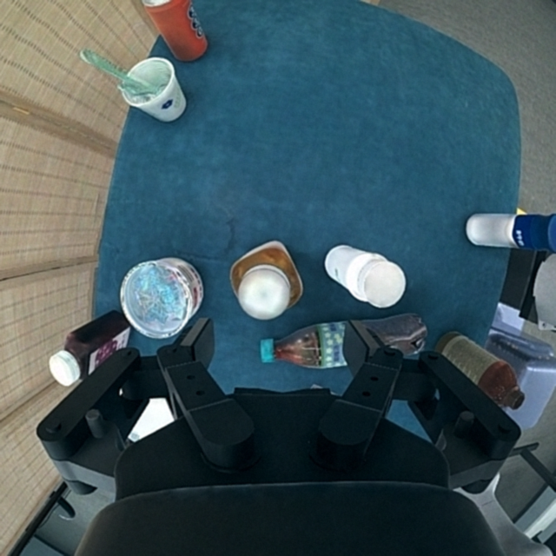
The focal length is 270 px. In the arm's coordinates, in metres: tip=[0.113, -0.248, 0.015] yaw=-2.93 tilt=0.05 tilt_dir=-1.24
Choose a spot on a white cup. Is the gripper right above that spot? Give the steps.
White cup: at (148, 69)
Going straight down, the gripper lands at: (278, 307)
Offset right in the image ≈ -0.178 m
Offset up in the image ≈ 0.286 m
Image right, in the arm's axes = (cos(yaw), sin(yaw)) = (cos(-2.93), sin(-2.93)) = (-0.978, -0.210)
Image up, in the arm's axes = (-sin(yaw), cos(yaw)) = (0.210, -0.978)
Move = offset right × image right + offset up × image up = -0.178 × (-0.978, -0.210) + 0.286 × (0.210, -0.978) = (0.234, -0.242) m
New position = tip + move = (0.113, -0.248) + (0.234, -0.242) = (0.347, -0.490) m
Distance to move = √(0.234² + (-0.242)²) = 0.337 m
Lined up (within 0.02 m)? 0.337 ≥ 0.02, so no
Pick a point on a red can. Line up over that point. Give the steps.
Red can: at (175, 32)
Going straight down, the gripper lands at: (278, 307)
Offset right in the image ≈ -0.142 m
Offset up in the image ≈ 0.337 m
Image right, in the arm's axes = (cos(yaw), sin(yaw)) = (cos(-2.93), sin(-2.93)) = (-0.978, -0.210)
Image up, in the arm's axes = (-sin(yaw), cos(yaw)) = (0.210, -0.978)
Move = offset right × image right + offset up × image up = -0.142 × (-0.978, -0.210) + 0.337 × (0.210, -0.978) = (0.210, -0.300) m
New position = tip + move = (0.113, -0.248) + (0.210, -0.300) = (0.323, -0.548) m
Distance to move = √(0.210² + (-0.300)²) = 0.366 m
Lined up to begin with (within 0.02 m)? 0.366 ≥ 0.02, so no
